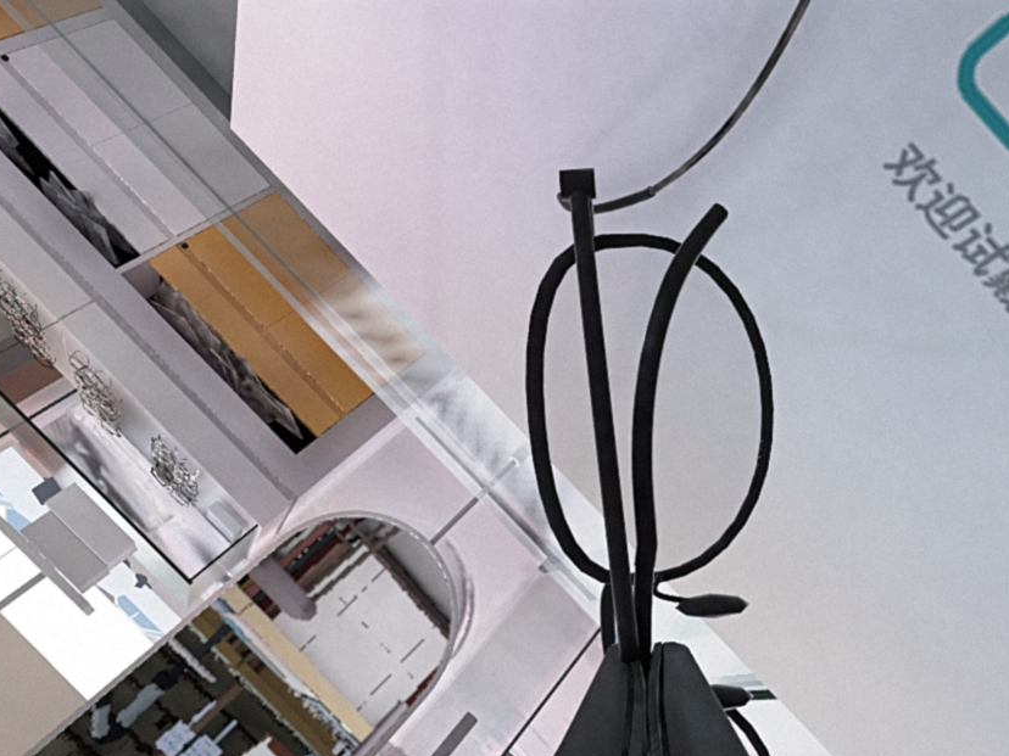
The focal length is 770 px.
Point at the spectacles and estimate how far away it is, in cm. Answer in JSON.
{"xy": [653, 404], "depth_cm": 9.5}
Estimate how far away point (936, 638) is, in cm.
24.5
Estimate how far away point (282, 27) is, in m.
0.255
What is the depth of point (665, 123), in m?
0.188
